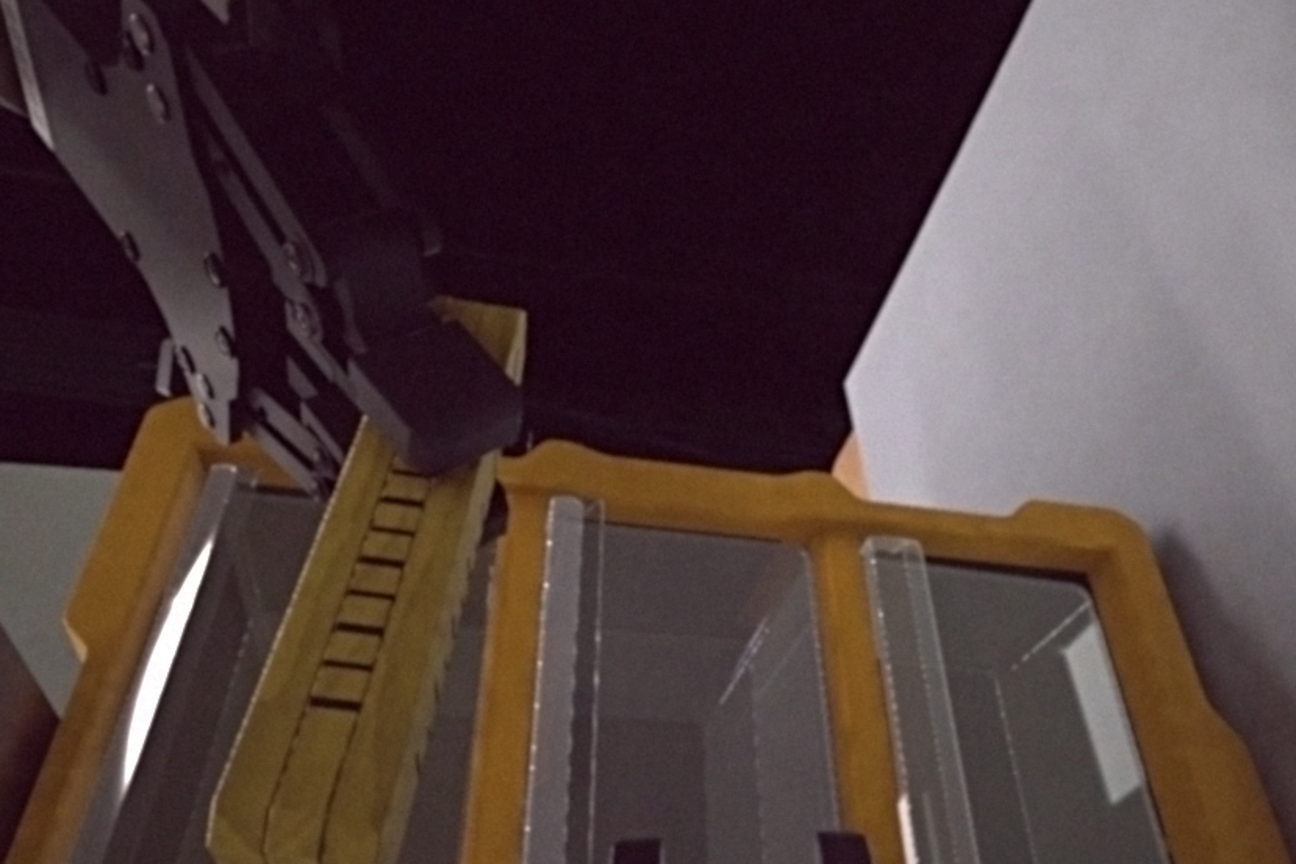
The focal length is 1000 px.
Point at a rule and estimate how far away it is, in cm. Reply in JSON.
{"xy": [386, 608], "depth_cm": 12.5}
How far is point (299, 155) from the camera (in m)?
0.153
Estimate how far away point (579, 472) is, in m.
0.291
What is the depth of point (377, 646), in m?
0.122
